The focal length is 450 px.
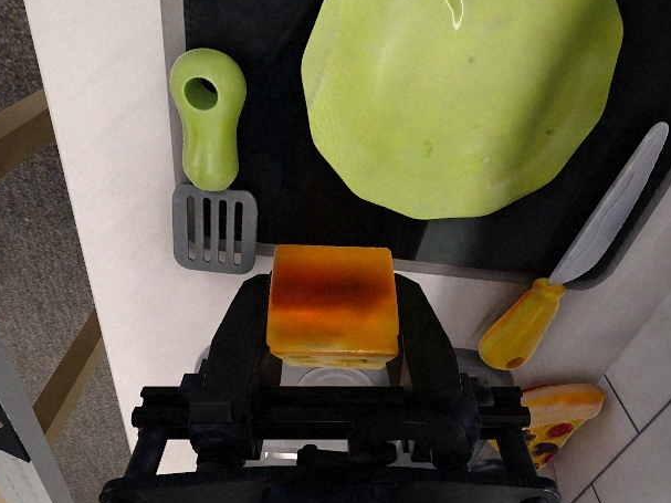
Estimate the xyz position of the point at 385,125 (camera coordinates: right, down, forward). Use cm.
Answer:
(1.8, -4.4, 15.7)

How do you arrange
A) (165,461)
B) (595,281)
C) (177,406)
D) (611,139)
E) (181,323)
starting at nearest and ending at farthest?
(177,406) → (611,139) → (595,281) → (181,323) → (165,461)

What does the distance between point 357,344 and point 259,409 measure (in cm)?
3.0

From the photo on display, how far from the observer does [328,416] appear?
110mm

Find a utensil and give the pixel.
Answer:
[603,222]

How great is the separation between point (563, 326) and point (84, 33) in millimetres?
241

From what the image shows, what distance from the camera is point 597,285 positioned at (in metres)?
0.210

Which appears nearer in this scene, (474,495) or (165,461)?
(474,495)

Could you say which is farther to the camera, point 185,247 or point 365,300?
point 185,247

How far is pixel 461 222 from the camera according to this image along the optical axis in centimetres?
18.5

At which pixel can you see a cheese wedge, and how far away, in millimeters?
[326,306], 124 millimeters

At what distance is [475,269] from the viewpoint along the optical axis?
19.9cm

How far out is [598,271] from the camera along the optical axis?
20.0 centimetres

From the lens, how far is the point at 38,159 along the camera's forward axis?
0.779 metres

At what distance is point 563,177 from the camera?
0.565 ft

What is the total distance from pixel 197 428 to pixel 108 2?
0.430 ft

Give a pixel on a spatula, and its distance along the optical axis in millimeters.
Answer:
(201, 144), 146 millimeters

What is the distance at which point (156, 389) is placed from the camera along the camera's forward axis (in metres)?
0.116

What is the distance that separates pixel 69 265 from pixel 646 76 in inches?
39.72

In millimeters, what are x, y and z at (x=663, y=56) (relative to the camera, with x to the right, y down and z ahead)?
(109, -64, 146)
